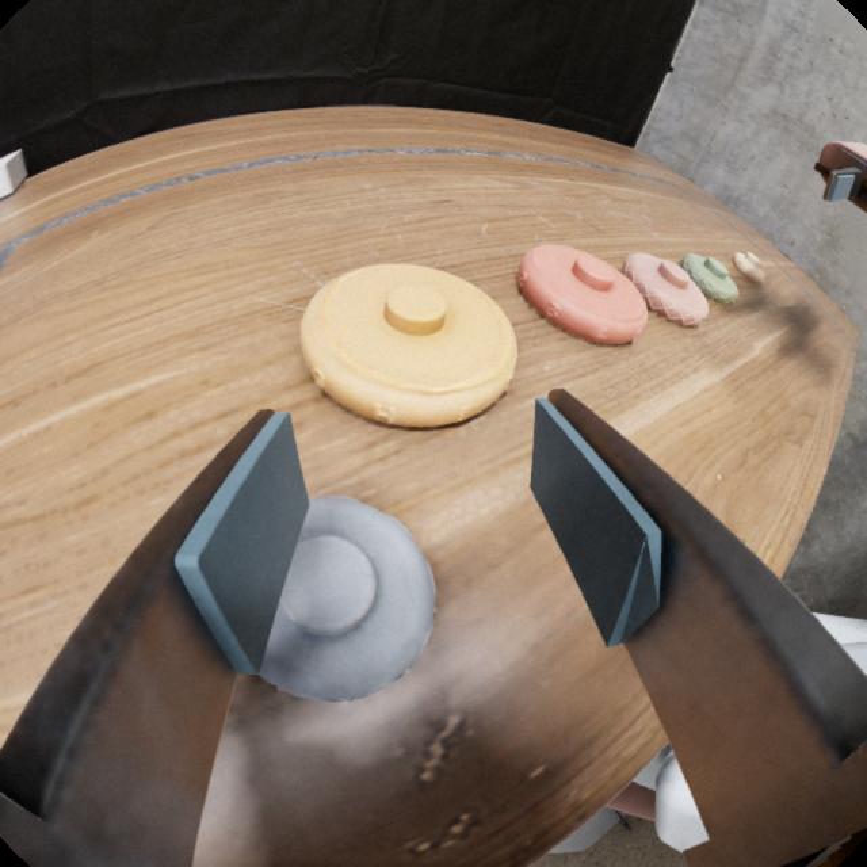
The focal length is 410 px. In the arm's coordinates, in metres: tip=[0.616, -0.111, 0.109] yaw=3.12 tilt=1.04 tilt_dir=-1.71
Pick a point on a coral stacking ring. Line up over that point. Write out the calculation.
Coral stacking ring: at (619, 316)
Going straight down, the gripper lands at: (394, 526)
Offset right in the picture ≈ 0.124 m
Offset up in the picture ≈ 0.113 m
Picture right, in the arm's axes = (cos(yaw), sin(yaw)) = (cos(3.12), sin(3.12)) = (-1.000, 0.022)
Picture up, in the arm's axes = (-sin(yaw), cos(yaw)) = (-0.022, -1.000)
Move = offset right * picture right + offset up * picture up = 0.124 * (-1.000, 0.022) + 0.113 * (-0.022, -1.000) = (-0.126, -0.110) m
New position = tip + move = (0.616, -0.111) + (-0.126, -0.110) = (0.490, -0.221) m
Distance to move = sqrt((-0.126)^2 + (-0.110)^2) = 0.167 m
Lined up to begin with (within 0.02 m)? 0.167 >= 0.02, so no
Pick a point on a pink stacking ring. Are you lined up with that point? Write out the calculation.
Pink stacking ring: at (671, 287)
Going straight down, the gripper lands at: (394, 526)
Offset right in the picture ≈ 0.196 m
Offset up in the picture ≈ 0.163 m
Picture right, in the arm's axes = (cos(yaw), sin(yaw)) = (cos(3.12), sin(3.12)) = (-1.000, 0.022)
Picture up, in the arm's axes = (-sin(yaw), cos(yaw)) = (-0.022, -1.000)
Move = offset right * picture right + offset up * picture up = 0.196 * (-1.000, 0.022) + 0.163 * (-0.022, -1.000) = (-0.200, -0.159) m
New position = tip + move = (0.616, -0.111) + (-0.200, -0.159) = (0.416, -0.270) m
Distance to move = sqrt((-0.200)^2 + (-0.159)^2) = 0.256 m
Lined up (within 0.02 m)? 0.256 >= 0.02, so no
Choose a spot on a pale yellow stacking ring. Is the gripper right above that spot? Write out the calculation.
Pale yellow stacking ring: at (453, 333)
Going straight down, the gripper lands at: (394, 526)
Offset right in the picture ≈ 0.025 m
Offset up in the picture ≈ 0.080 m
Picture right, in the arm's axes = (cos(yaw), sin(yaw)) = (cos(3.12), sin(3.12)) = (-1.000, 0.022)
Picture up, in the arm's axes = (-sin(yaw), cos(yaw)) = (-0.022, -1.000)
Move = offset right * picture right + offset up * picture up = 0.025 * (-1.000, 0.022) + 0.080 * (-0.022, -1.000) = (-0.027, -0.079) m
New position = tip + move = (0.616, -0.111) + (-0.027, -0.079) = (0.589, -0.190) m
Distance to move = sqrt((-0.027)^2 + (-0.079)^2) = 0.083 m
Lined up (within 0.02 m)? 0.083 >= 0.02, so no
